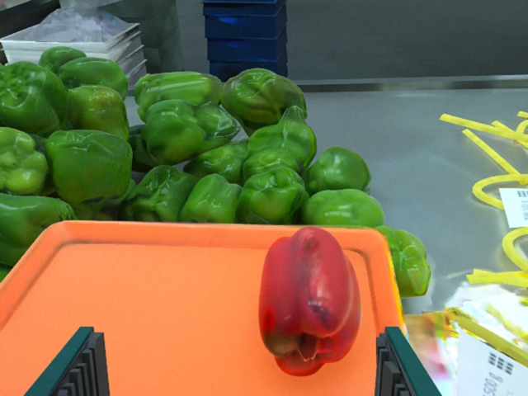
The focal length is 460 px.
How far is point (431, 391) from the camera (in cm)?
10.9
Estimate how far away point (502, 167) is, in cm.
67.6
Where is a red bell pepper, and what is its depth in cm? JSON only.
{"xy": [327, 292], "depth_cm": 25.7}
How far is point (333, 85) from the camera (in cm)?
94.0
